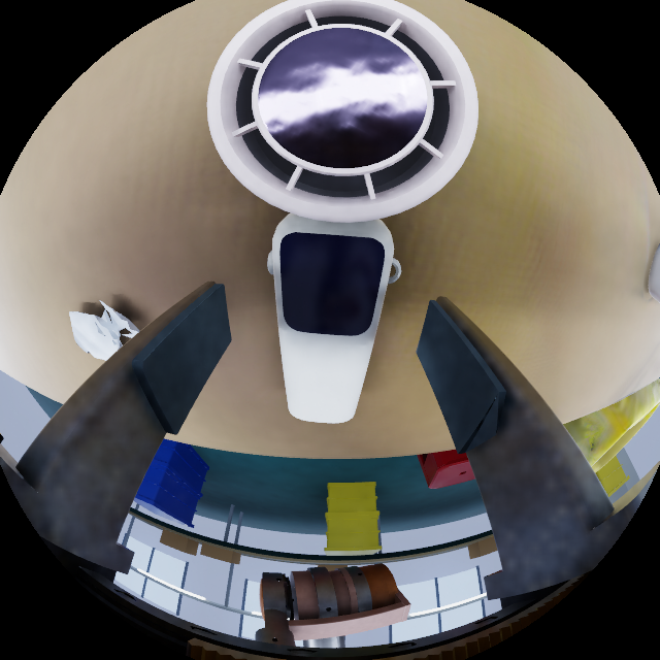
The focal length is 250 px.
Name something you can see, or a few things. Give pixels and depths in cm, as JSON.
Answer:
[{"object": "white handheld fan", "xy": [283, 121], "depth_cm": 3.2}]

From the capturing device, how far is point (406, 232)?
96mm

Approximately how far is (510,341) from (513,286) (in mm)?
40

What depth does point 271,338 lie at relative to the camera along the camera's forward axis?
0.128 m

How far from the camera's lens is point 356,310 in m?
0.077

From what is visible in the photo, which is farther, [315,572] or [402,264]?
[315,572]

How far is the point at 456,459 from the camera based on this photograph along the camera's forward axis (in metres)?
0.725

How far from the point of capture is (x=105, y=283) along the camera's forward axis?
108 millimetres

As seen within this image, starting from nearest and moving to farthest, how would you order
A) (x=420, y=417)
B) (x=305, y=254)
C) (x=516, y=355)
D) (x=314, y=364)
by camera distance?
(x=305, y=254), (x=314, y=364), (x=516, y=355), (x=420, y=417)

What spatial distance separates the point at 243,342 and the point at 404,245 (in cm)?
9.7

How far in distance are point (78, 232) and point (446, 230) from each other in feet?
0.693

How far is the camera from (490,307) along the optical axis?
11.4 centimetres

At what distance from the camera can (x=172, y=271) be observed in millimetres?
106

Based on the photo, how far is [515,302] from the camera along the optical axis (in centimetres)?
11.1

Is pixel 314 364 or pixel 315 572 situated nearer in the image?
pixel 314 364

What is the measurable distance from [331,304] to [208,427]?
17.7 cm

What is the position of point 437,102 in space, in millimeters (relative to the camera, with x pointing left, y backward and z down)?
(-24, -35, -52)

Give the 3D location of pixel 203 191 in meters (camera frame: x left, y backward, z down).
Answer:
(0.055, -0.086, -0.061)
